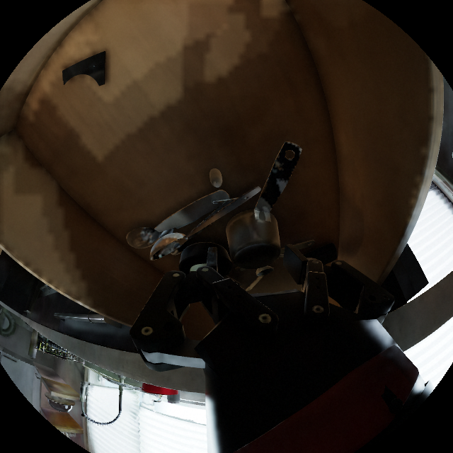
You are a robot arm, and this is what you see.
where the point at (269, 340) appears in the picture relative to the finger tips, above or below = below
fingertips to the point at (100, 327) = left: 24.6cm, down: 16.8cm, forward: 3.9cm
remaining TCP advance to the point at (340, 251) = 4.0cm
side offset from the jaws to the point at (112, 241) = left: 15.3cm
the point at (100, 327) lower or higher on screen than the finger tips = lower
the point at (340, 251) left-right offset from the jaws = right: 14.4cm
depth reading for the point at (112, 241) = 18.3cm
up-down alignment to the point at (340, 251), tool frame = down: 2.5cm
